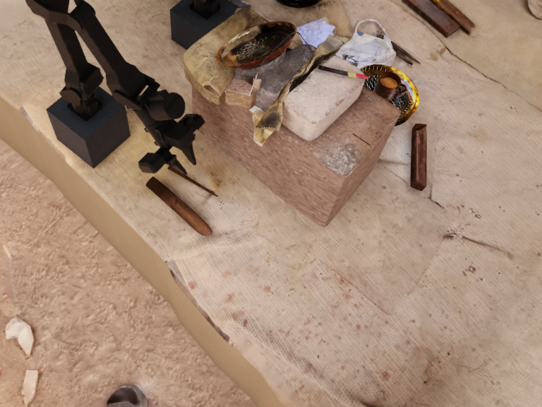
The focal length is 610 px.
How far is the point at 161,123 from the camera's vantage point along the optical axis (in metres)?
1.368

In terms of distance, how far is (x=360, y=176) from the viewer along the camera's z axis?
60.66 inches

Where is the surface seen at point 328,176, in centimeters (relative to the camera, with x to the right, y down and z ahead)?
(13.0, -6.2, 139.5)

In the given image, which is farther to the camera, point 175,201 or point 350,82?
point 175,201

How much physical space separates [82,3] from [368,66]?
0.874 m

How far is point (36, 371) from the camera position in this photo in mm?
1739

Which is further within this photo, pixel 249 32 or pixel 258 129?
pixel 249 32

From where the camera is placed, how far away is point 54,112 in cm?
150.7

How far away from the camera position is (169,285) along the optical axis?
66.24 inches

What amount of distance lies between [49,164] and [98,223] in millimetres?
232

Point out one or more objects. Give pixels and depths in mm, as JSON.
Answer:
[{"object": "flat brown wooden stick", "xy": [193, 215], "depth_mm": 1554}, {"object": "pale stone block", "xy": [334, 97], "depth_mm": 1376}, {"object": "dark engraved round dish", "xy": [265, 35], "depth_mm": 1501}, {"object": "worn beige sacking", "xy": [199, 74], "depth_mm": 1439}]

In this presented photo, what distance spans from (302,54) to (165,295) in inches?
32.75

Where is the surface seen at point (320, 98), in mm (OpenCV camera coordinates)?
(109, -234, 1368)

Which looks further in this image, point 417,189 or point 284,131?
point 417,189

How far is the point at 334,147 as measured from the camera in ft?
4.580

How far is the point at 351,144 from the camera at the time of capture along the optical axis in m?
1.405

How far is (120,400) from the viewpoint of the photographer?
1703 mm

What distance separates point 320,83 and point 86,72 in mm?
535
